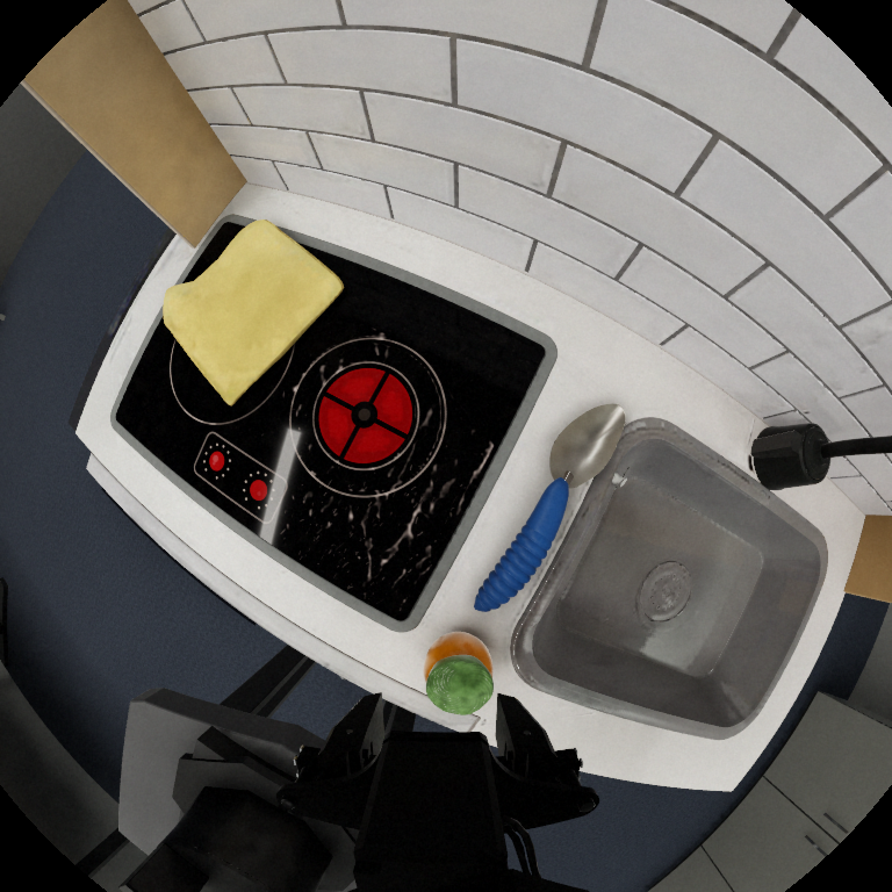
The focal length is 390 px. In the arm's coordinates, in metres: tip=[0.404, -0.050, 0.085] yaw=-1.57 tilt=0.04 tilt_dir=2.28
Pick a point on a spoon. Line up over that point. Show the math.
Spoon: at (575, 444)
Where the gripper would land: (441, 698)
Gap right in the picture: about 0.076 m
Gap up in the picture: about 0.130 m
Picture right, in the arm's axes = (cos(yaw), sin(yaw)) = (cos(-1.57), sin(-1.57)) = (0.001, -1.000)
Picture up, in the arm's axes = (-sin(yaw), cos(yaw)) = (1.000, 0.001)
Move = gap right * picture right + gap up * picture up = 0.076 * (0.001, -1.000) + 0.130 * (1.000, 0.001) = (0.130, -0.076) m
New position = tip + move = (0.404, -0.050) + (0.130, -0.076) = (0.534, -0.126) m
Distance to move = sqrt(0.130^2 + (-0.076)^2) = 0.151 m
Lined up before the move (within 0.02 m)? 0.151 >= 0.02, so no
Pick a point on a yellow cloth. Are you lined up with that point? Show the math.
Yellow cloth: at (263, 308)
Where the gripper would land: (441, 698)
Gap right in the picture: about -0.121 m
Gap up in the picture: about 0.219 m
Picture right, in the arm's axes = (cos(yaw), sin(yaw)) = (cos(-1.57), sin(-1.57)) = (0.001, -1.000)
Picture up, in the arm's axes = (-sin(yaw), cos(yaw)) = (1.000, 0.001)
Move = gap right * picture right + gap up * picture up = -0.121 * (0.001, -1.000) + 0.219 * (1.000, 0.001) = (0.219, 0.121) m
New position = tip + move = (0.404, -0.050) + (0.219, 0.121) = (0.623, 0.071) m
Distance to move = sqrt(0.219^2 + 0.121^2) = 0.250 m
Lined up (within 0.02 m)? 0.250 >= 0.02, so no
